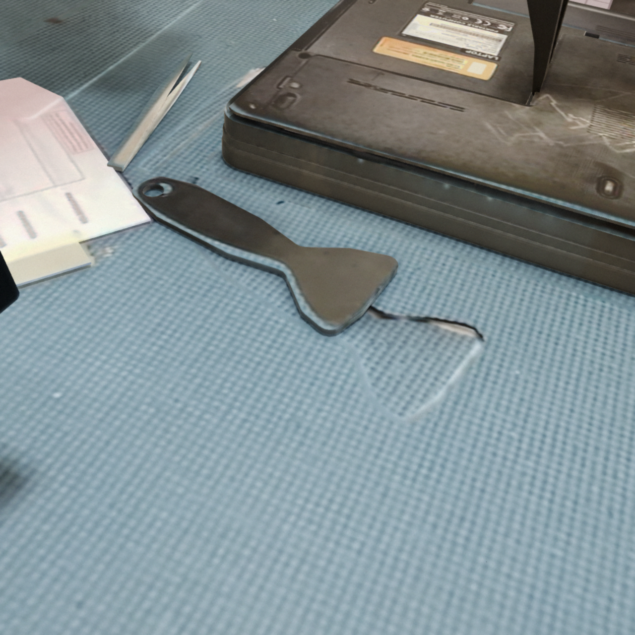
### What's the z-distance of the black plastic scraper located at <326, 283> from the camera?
11.6 inches

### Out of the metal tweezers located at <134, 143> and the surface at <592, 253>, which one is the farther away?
the metal tweezers located at <134, 143>

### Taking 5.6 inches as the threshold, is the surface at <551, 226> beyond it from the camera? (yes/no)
yes

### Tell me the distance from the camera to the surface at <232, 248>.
12.1 inches

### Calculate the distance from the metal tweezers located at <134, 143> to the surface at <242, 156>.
2.4 inches

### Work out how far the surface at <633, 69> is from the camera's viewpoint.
15.3 inches

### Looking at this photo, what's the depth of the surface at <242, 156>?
13.7 inches

